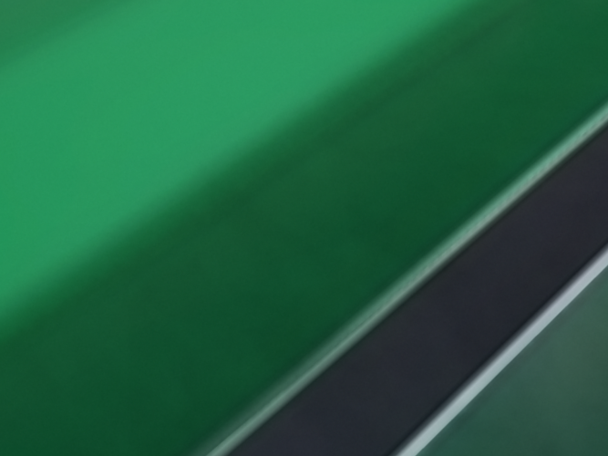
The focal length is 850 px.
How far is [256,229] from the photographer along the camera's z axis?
1.088 feet

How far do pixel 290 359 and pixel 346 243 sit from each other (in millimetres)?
55

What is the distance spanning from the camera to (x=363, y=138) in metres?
0.362

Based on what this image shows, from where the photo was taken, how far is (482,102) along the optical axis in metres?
0.375

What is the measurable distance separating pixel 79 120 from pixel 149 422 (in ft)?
0.492

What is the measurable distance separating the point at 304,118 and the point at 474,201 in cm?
8.3

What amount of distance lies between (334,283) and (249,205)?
0.164ft

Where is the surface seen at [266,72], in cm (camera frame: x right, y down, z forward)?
(-1.7, -7.2, 38.9)

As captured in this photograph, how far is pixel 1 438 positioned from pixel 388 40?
243 mm

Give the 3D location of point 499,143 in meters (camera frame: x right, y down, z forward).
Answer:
(0.083, -0.036, 0.359)

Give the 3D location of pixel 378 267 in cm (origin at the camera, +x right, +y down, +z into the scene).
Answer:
(2.8, 1.5, 32.0)

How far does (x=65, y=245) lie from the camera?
328 millimetres

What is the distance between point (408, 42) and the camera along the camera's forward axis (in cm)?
40.1

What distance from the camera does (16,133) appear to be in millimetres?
366

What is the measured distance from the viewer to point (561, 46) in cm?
39.8

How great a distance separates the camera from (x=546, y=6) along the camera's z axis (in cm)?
41.7

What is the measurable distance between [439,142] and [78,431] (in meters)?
0.184

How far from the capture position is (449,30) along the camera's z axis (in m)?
0.406
